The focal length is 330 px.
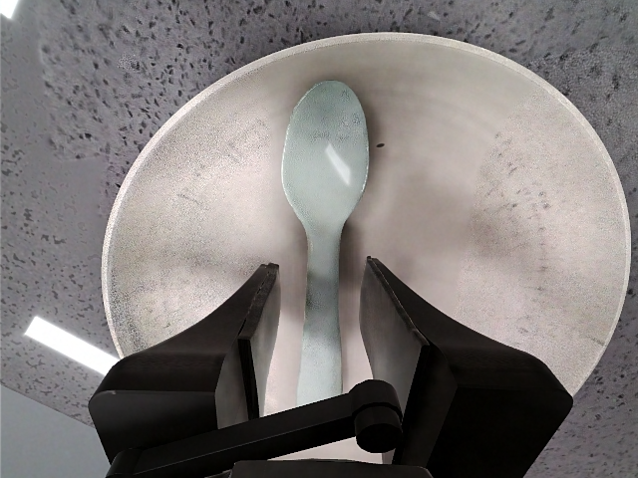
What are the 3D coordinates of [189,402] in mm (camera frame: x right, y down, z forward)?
(-21, 27, 53)

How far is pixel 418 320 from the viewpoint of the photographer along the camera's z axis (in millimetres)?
77

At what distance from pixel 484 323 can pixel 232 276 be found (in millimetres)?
120

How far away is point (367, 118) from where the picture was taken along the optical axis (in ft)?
0.392

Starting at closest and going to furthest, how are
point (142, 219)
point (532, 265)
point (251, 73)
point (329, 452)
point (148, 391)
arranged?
1. point (148, 391)
2. point (251, 73)
3. point (142, 219)
4. point (532, 265)
5. point (329, 452)

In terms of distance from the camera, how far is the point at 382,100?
4.50 inches

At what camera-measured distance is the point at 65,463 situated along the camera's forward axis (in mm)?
1301

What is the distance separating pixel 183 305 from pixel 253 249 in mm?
40

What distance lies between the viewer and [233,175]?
126 mm

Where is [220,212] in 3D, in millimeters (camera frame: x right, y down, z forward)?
(-40, -11, 132)

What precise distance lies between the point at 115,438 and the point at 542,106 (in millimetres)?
139

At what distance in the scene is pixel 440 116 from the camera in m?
0.118

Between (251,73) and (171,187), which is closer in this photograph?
(251,73)

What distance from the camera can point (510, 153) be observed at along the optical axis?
0.399 ft

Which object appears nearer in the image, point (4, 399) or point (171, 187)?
point (171, 187)

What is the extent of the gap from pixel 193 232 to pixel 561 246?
15.0 centimetres

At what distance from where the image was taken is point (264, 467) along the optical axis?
36 millimetres

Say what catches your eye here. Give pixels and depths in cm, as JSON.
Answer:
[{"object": "plastic spoon", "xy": [334, 192], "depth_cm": 12.7}]
